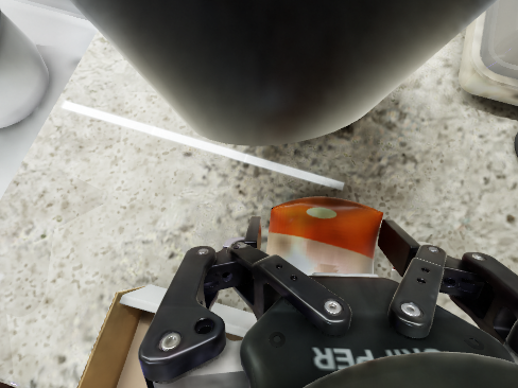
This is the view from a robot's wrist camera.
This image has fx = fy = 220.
<question>Horizontal alignment with the surface at (x=122, y=91) requires moving which way, left or right?</question>
<answer>The surface at (x=122, y=91)? left.</answer>
<question>Along the approach direction, how far must the gripper still advance to reach the surface at (x=358, y=175)?</question>
<answer>That'd be 2.5 inches.</answer>
<question>Check whether the end effector's approach axis comes within 0.9 inches of the surface at (x=358, y=175). Reply YES or NO.</question>
<answer>NO</answer>
<question>Would moving the gripper 10 inches in its pointing direction leave it still before the surface at (x=122, y=91)? Reply YES or NO.</question>
<answer>NO</answer>
